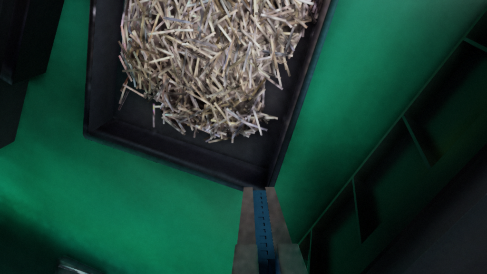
Input: Test item: indicate whether point column 42, row 73 is located left or right of the gripper.
1: right
2: left
Output: 2
Input: Test item: indicate whether point column 59, row 208 is located left or right of the gripper.
1: left
2: right
Output: 1
Input: Test item: indicate whether point column 282, row 171 is located left or right of the gripper.
1: left
2: right
Output: 2
Input: Looking down the gripper's axis, how far ahead of the tips is point column 282, row 171?
1: 387 millimeters
2: 196 millimeters
Output: 2
Input: How far does the arm still need to advance before the fingertips are even with point column 42, row 73?
1: 225 millimeters
2: 494 millimeters
Output: 1
